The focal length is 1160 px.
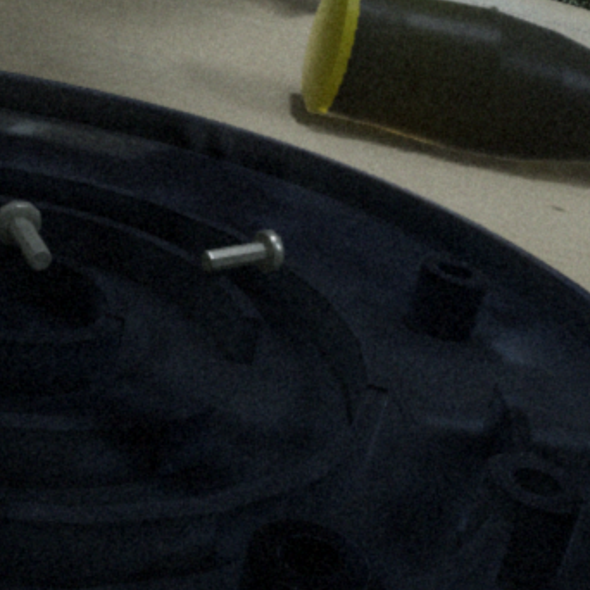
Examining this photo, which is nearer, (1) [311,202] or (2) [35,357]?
(2) [35,357]

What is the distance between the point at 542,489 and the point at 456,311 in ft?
0.126

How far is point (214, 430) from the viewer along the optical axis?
10.0 centimetres

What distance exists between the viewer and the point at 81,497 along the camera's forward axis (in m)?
0.086

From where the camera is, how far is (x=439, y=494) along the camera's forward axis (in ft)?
0.327

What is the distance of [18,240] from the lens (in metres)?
0.108

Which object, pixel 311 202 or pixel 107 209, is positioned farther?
pixel 311 202

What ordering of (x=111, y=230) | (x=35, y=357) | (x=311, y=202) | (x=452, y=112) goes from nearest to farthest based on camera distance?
(x=35, y=357), (x=111, y=230), (x=311, y=202), (x=452, y=112)

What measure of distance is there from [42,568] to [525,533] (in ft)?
0.117

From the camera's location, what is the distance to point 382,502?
9.6 cm

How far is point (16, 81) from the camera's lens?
0.167 metres

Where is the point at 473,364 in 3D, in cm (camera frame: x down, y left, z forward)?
(0.8, -1.9, 12.6)

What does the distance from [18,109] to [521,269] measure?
0.251ft

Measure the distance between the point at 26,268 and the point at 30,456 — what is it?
0.101ft

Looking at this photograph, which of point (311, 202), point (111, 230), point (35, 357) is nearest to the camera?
point (35, 357)

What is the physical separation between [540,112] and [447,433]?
5.71 inches

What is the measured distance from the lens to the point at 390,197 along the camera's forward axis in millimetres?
163

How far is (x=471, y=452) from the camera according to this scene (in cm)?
10.8

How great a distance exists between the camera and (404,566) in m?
0.089

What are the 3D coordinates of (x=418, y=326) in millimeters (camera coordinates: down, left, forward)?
(4, -14, 131)

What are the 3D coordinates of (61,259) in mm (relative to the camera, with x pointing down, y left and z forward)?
(-3, 22, 112)

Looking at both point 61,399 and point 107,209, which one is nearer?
point 61,399
